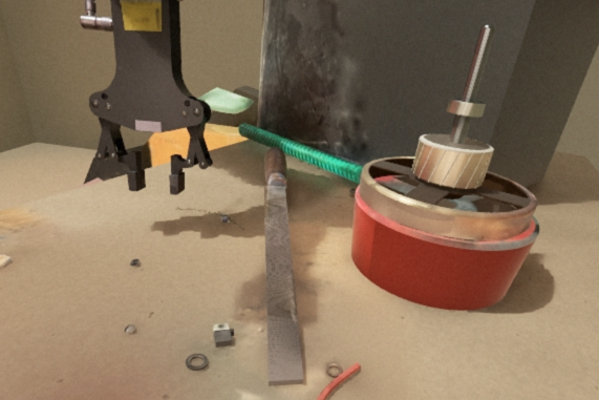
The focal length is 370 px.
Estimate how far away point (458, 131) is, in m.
0.281
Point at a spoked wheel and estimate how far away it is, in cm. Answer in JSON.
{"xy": [456, 158], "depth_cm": 26.9}
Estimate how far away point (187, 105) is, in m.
0.291
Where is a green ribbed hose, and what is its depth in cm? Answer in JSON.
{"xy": [349, 169], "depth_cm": 51.3}
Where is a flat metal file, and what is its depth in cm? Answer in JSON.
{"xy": [280, 295], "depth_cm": 26.5}
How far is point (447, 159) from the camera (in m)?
0.272
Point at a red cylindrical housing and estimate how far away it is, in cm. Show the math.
Location: (466, 266)
Edges: (351, 238), (519, 268)
Size in pixels = √((519 − 351)² + (268 − 238)²) = 171 px
Actual size ≈ 12.9 cm
Distance from the camera = focal length × actual size / size in pixels = 370 × 12.9 / 171 = 27.9 cm
